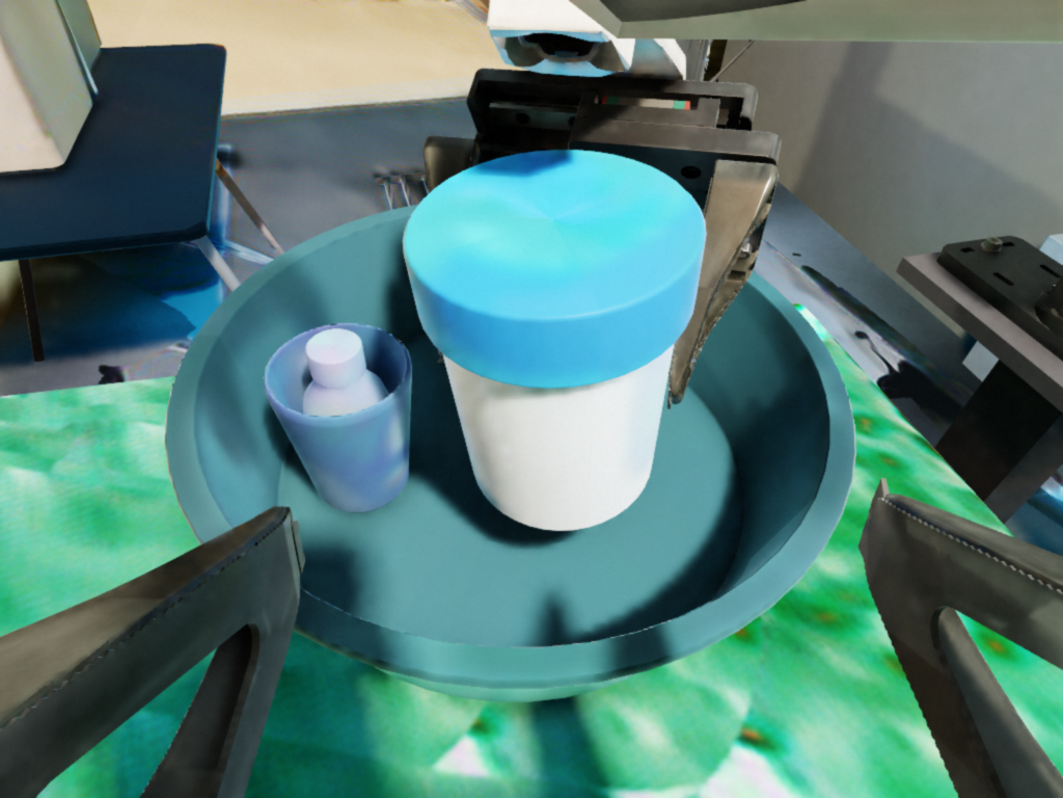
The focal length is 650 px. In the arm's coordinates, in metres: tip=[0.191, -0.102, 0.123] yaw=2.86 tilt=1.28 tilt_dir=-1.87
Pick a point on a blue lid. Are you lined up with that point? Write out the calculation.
Blue lid: pixel (595, 294)
Going straight down, the gripper lands at: (539, 792)
Offset right in the image ≈ 0.008 m
Offset up in the image ≈ 0.071 m
Image right, in the arm's axes = (cos(yaw), sin(yaw)) = (cos(2.86), sin(2.86)) = (-0.961, 0.278)
Image up, in the arm's axes = (-sin(yaw), cos(yaw)) = (-0.278, -0.961)
Move = offset right × image right + offset up × image up = 0.008 × (-0.961, 0.278) + 0.071 × (-0.278, -0.961) = (-0.027, -0.066) m
New position = tip + move = (0.191, -0.102) + (-0.027, -0.066) = (0.164, -0.168) m
Length of the move = √((-0.027)² + (-0.066)²) = 0.071 m
Lined up (within 0.02 m)? 0.071 ≥ 0.02, so no
